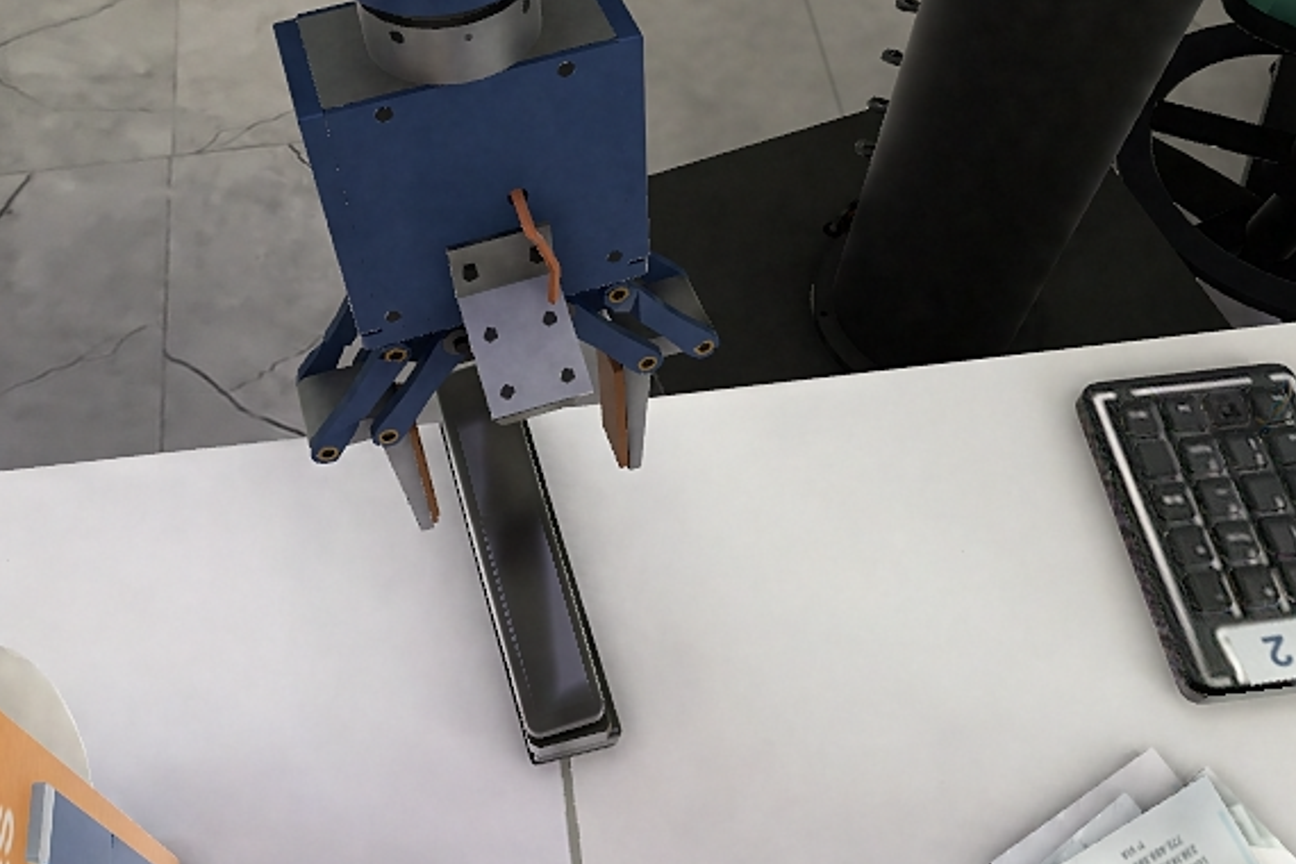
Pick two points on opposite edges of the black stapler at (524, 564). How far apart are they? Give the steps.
True span ≈ 15.5 cm
Edges: (468, 366), (578, 754)
Apparent span = √((578 - 468)² + (754 - 366)²) = 403 px
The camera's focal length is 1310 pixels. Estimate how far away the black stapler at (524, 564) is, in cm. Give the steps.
Depth = focal length · true span / apparent span = 1310 · 15.5 / 403 = 50.4 cm
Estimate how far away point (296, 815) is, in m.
0.498
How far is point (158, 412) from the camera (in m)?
1.539
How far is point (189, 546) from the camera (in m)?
0.556
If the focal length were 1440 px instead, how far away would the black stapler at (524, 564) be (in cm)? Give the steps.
Depth = focal length · true span / apparent span = 1440 · 15.5 / 403 = 55.4 cm
